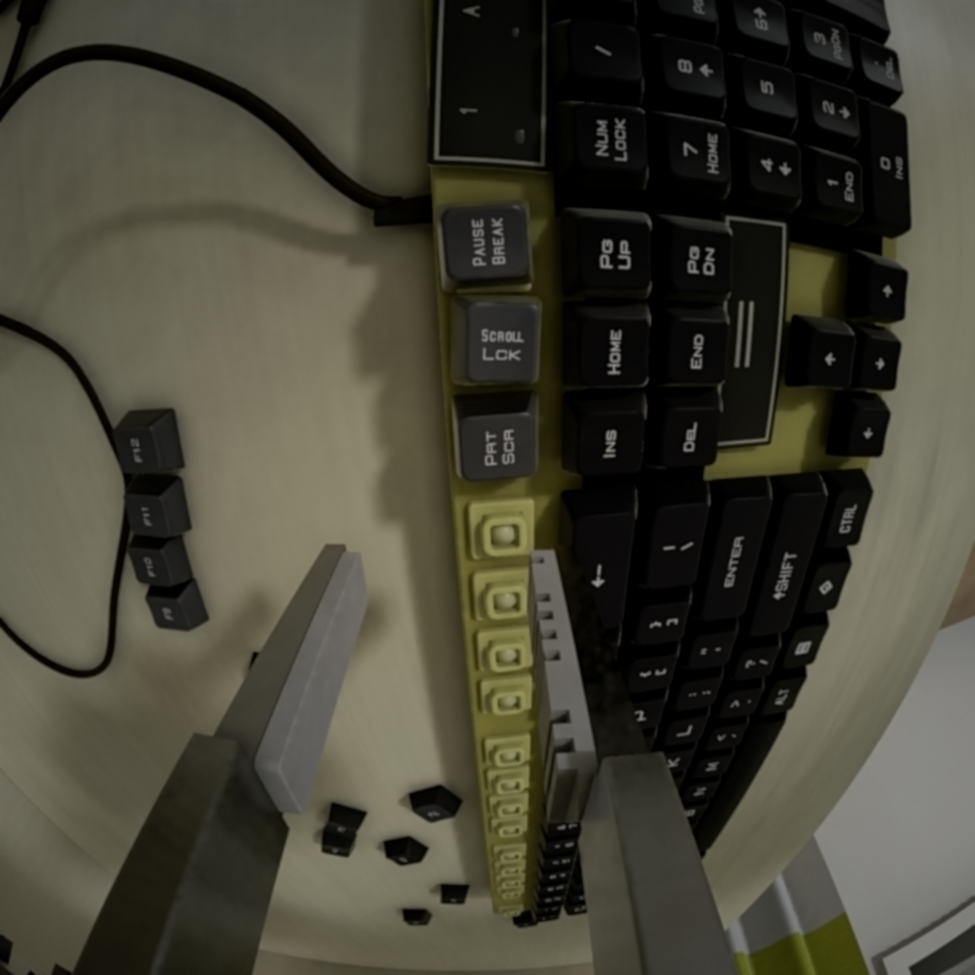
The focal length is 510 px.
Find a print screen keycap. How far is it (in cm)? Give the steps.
Pixel: (485, 450)
Edges: (494, 391), (499, 479)
Size in the image = √((499 − 494)² + (479 − 391)²) = 88 px
True size ≈ 1.8 cm
Distance = focal length × true size / size in the image = 510 × 1.8 / 88 = 10.4 cm
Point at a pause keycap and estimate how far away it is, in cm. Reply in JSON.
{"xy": [493, 233], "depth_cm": 8.3}
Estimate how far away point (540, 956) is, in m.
0.349
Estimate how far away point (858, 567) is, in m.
0.148
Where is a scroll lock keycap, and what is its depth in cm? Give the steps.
Pixel: (490, 335)
Edges: (496, 295), (496, 383)
Size in the image = 383 − 295 = 88 px
True size ≈ 1.7 cm
Distance = focal length × true size / size in the image = 510 × 1.7 / 88 = 9.9 cm
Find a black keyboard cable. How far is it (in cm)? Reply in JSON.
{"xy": [318, 167], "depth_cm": 8.5}
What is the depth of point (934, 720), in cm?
92.9
